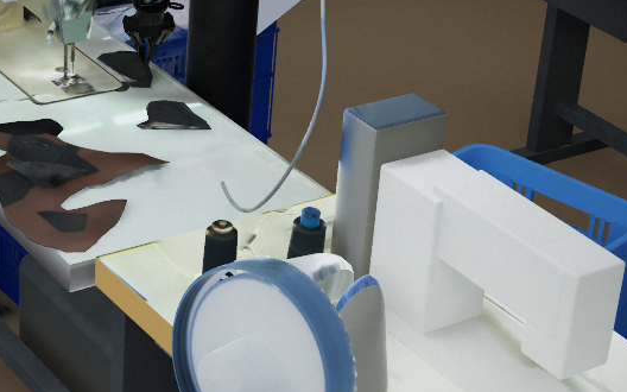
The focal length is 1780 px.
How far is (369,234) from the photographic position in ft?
8.32

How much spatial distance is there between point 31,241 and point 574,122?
223.3cm

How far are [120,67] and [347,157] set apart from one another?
897 mm

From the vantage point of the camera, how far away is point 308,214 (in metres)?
2.54

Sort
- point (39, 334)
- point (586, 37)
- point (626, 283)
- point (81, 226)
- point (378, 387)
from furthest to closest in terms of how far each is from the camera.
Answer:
point (586, 37) > point (39, 334) > point (626, 283) > point (81, 226) > point (378, 387)

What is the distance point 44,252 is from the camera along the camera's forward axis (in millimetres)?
2729

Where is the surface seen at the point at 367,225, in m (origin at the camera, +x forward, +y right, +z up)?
(2.527, 0.077, -0.041)

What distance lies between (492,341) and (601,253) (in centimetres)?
28.3

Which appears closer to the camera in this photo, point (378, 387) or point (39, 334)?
point (378, 387)

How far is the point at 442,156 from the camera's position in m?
2.52

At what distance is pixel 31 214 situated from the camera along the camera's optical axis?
2.78 meters

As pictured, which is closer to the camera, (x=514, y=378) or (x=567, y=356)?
(x=567, y=356)

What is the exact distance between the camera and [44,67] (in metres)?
3.29

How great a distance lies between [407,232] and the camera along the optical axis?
2.46 meters

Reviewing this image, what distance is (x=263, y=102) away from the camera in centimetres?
408.7

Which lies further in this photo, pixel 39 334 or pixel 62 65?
pixel 39 334

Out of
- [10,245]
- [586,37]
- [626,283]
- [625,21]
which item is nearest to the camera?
[626,283]

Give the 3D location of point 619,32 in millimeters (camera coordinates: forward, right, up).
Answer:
(4252, 728, 388)

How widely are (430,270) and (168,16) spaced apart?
981mm

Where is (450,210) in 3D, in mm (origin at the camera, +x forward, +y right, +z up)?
(2394, 184, -20)

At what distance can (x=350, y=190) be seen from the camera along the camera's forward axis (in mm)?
2536

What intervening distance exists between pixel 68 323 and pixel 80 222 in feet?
2.47

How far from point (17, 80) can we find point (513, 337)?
1162 mm
